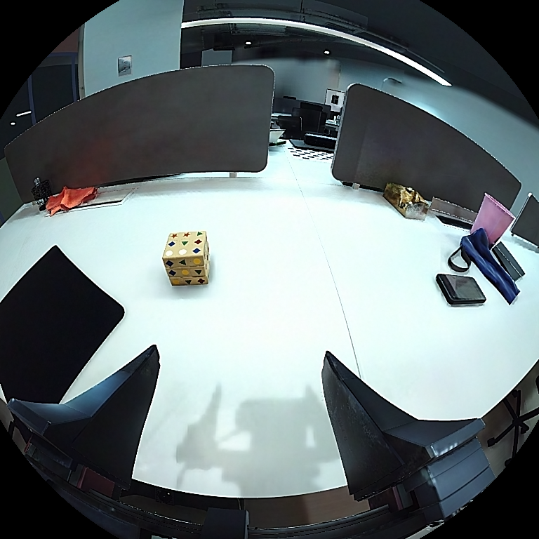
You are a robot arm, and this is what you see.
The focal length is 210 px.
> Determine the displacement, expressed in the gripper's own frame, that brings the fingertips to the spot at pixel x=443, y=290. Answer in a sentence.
The fingertips will meet the spot at pixel x=443, y=290 after a gripper-frame move of 14.7 inches to the right, 3.0 inches down and 7.3 inches forward.
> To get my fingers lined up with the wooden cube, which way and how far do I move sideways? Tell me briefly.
About 3.3 inches to the left, I think.
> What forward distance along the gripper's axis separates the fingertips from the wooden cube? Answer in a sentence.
I'd say 7.1 inches.
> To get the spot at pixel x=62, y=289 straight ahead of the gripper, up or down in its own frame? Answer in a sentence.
In the tool frame, the vertical direction toward the spot at pixel x=62, y=289 is down.
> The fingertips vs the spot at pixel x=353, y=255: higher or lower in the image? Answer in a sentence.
In the image, the fingertips appear lower than the spot at pixel x=353, y=255.
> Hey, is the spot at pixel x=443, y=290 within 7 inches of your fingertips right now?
No.
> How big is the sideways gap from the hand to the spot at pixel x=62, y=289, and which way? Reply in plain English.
Roughly 13.8 inches to the left for the spot at pixel x=62, y=289.
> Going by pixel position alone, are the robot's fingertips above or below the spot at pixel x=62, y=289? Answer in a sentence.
In the 2D image, the robot's fingertips are below the spot at pixel x=62, y=289.
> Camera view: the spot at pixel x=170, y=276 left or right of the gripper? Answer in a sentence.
That's left.
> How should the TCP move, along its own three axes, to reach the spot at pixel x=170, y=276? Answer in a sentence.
The TCP reaches the spot at pixel x=170, y=276 after a tool-frame translation of 4.5 inches to the left, 1.3 inches down and 7.4 inches forward.
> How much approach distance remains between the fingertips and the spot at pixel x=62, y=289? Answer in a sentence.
The spot at pixel x=62, y=289 is 6.5 inches ahead.
